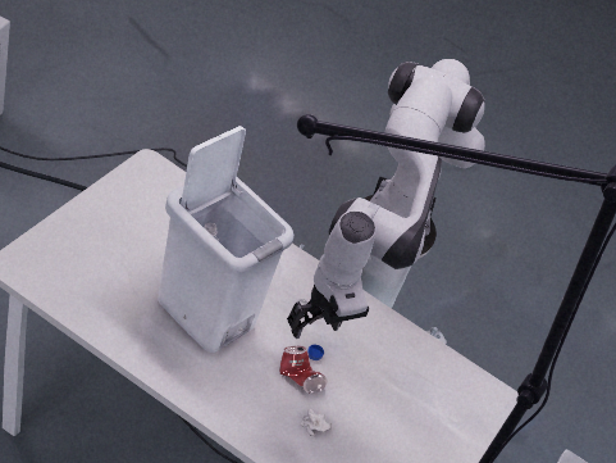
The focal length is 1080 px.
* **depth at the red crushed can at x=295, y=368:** 2.49m
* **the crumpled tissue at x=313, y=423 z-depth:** 2.42m
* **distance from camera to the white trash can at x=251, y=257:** 2.27m
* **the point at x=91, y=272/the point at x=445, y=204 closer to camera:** the point at x=91, y=272
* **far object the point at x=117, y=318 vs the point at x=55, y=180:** the point at x=55, y=180
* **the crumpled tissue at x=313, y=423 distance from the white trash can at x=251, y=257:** 0.43m
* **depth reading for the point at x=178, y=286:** 2.46m
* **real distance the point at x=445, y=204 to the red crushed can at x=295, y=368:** 1.84m
